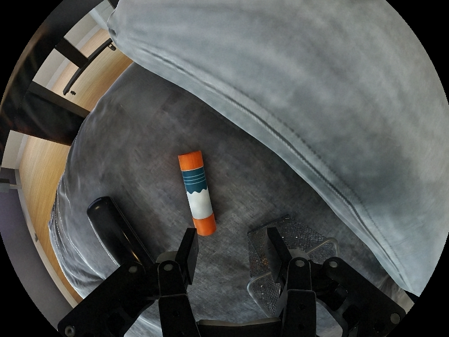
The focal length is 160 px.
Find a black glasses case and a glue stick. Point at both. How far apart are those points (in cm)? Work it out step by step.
Black glasses case: pixel (125, 238), depth ≈ 18.2 cm
Glue stick: pixel (192, 178), depth ≈ 17.5 cm
Offset across the image ≈ 13.5 cm
Depth offset = 18.2 − 17.5 = 0.7 cm
Straight-line distance = √(offset across the image² + depth offset²) = √(13.5² + 0.7²) = 13.5 cm
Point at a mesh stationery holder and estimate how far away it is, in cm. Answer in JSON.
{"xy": [260, 274], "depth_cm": 11.8}
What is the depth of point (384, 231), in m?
0.075
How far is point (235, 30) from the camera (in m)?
0.061
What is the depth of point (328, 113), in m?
0.064
